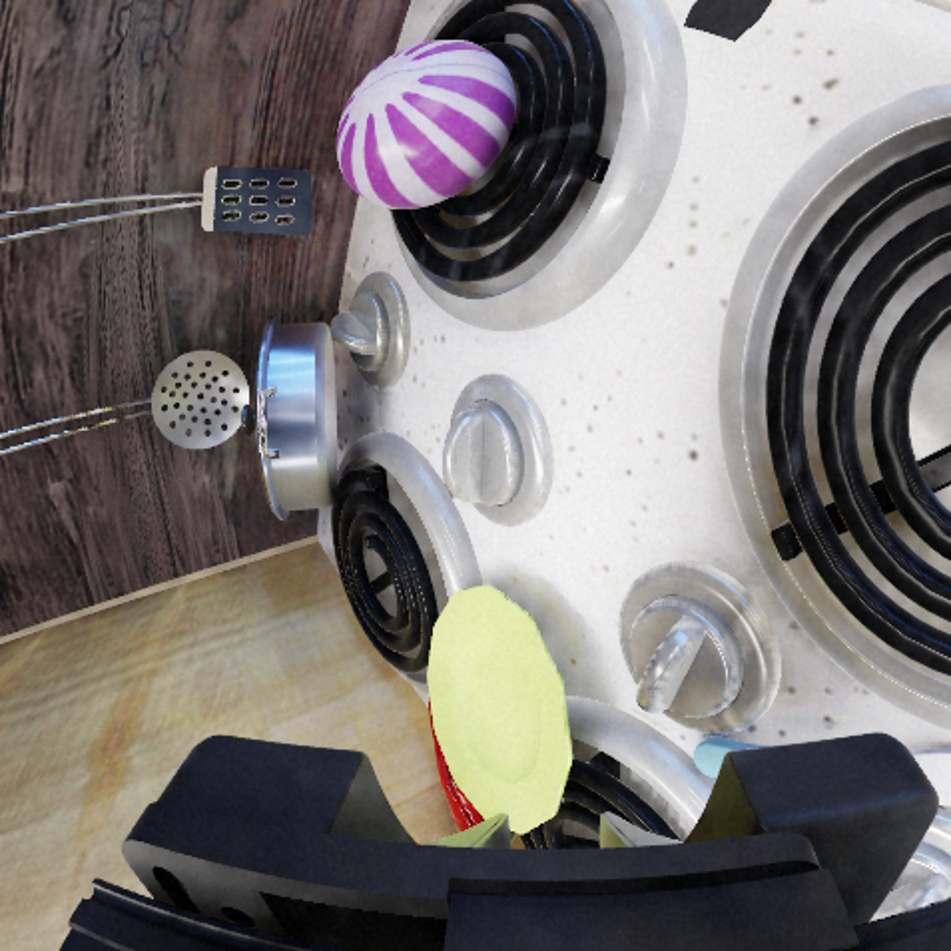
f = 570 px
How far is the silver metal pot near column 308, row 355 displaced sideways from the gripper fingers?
0.100 m left
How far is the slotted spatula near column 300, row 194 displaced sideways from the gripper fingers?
0.108 m left
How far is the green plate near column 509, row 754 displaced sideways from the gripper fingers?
0.018 m left
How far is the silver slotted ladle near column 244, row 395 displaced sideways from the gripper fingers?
0.149 m left
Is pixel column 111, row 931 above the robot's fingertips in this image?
no
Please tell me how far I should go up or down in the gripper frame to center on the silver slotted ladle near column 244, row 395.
0.104 m up
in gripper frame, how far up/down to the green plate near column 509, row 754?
0.027 m down
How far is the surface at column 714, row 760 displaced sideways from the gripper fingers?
0.048 m right
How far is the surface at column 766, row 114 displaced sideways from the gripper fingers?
0.050 m right
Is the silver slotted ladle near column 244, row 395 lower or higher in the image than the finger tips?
higher
